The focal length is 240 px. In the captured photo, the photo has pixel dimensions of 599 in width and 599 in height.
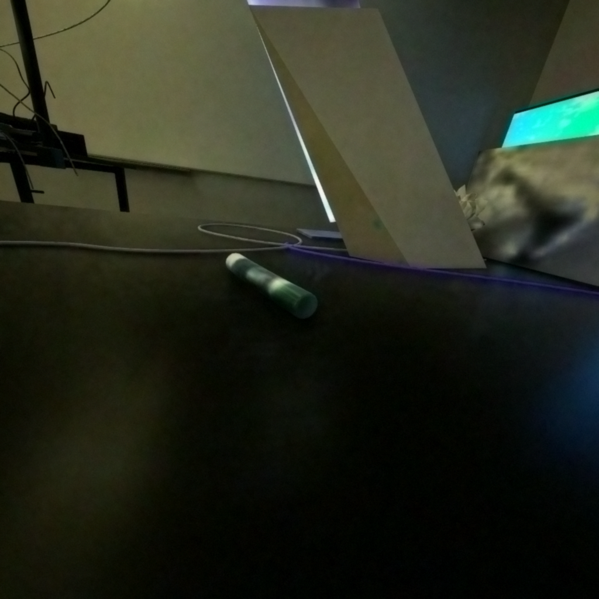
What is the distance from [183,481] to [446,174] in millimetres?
409

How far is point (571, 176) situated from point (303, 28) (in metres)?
0.445

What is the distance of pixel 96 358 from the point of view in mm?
102

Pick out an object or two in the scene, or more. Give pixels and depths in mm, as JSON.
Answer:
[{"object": "marker pen", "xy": [274, 283], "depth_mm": 166}, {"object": "flat rectangular slab", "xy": [316, 236], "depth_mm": 480}, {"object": "tilted rectangular panel", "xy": [393, 174], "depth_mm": 293}]

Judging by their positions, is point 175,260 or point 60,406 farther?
point 175,260

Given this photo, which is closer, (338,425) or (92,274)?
(338,425)

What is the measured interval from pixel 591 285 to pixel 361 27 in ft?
1.515

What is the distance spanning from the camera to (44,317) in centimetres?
12.6

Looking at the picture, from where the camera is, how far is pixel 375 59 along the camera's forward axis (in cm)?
25.5

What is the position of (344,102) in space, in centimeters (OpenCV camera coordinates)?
(4.7, -20.6, 25.3)

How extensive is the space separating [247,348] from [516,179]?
58.0 centimetres

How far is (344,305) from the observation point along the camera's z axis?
0.187 m

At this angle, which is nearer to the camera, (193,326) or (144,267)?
(193,326)

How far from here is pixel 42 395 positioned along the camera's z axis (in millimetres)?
83

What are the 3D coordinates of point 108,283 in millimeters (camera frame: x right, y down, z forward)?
(-137, -11, 174)

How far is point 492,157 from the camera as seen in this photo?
0.475 metres

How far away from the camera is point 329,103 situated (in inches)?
9.76

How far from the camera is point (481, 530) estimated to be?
6.1 cm
